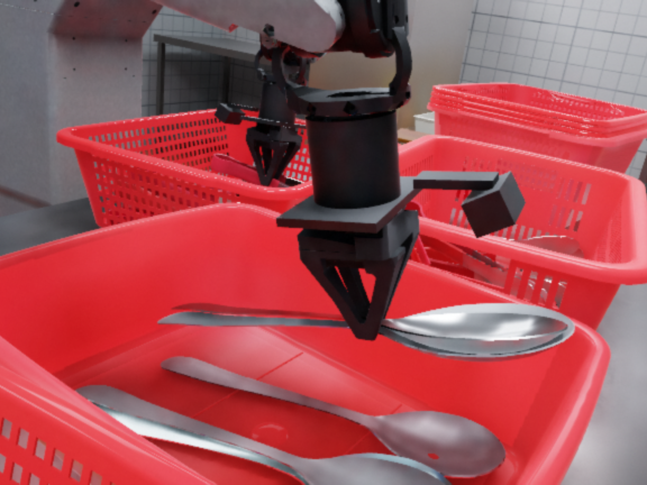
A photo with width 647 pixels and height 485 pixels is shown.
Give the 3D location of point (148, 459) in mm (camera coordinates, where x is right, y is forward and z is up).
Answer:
(-70, 245, -87)

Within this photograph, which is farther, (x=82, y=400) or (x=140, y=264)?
(x=140, y=264)

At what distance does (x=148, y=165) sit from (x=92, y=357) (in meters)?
0.243

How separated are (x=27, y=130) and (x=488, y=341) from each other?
0.848 m

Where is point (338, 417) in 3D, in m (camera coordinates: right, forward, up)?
(0.013, 0.490, -0.142)

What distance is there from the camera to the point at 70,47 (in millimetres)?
910

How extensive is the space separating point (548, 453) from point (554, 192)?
65.2 cm

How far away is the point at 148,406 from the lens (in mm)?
459

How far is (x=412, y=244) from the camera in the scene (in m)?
0.410

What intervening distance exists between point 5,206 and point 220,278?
0.609 metres

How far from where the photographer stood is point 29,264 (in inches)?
18.38

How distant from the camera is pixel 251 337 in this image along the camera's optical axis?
589 mm

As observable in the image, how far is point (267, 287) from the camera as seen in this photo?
1.996ft

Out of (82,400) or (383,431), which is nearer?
(82,400)

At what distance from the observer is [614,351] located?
662 mm

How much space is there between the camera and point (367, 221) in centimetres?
34.2

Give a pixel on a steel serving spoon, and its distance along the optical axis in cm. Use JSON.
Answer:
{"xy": [464, 340], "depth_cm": 35.5}

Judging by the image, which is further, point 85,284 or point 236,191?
point 236,191

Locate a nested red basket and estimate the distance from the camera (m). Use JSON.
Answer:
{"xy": [521, 98], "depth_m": 1.404}
